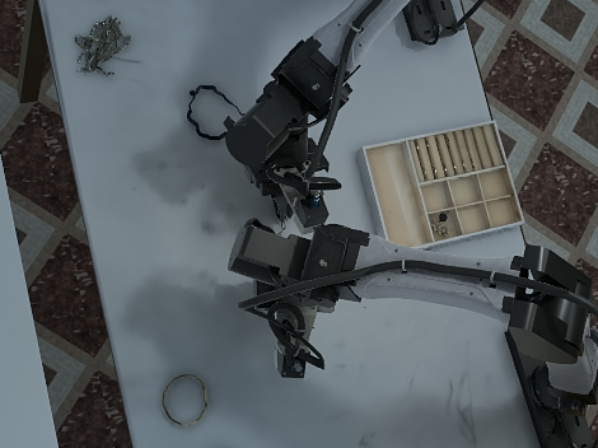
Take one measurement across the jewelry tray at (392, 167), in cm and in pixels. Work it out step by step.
Real size ≈ 15.8 cm
Edge pixels: (427, 133), (453, 241)
Apparent size = √((453 - 427)² + (241 - 133)²) = 111 px
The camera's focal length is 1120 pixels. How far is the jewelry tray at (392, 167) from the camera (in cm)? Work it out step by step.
Depth = focal length · real size / apparent size = 1120 · 15.8 / 111 = 159.4 cm
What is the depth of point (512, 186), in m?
1.61
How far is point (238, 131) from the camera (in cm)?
132.2
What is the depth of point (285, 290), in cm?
120.0
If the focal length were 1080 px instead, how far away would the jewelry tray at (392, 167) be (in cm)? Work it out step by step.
Depth = focal length · real size / apparent size = 1080 · 15.8 / 111 = 153.7 cm
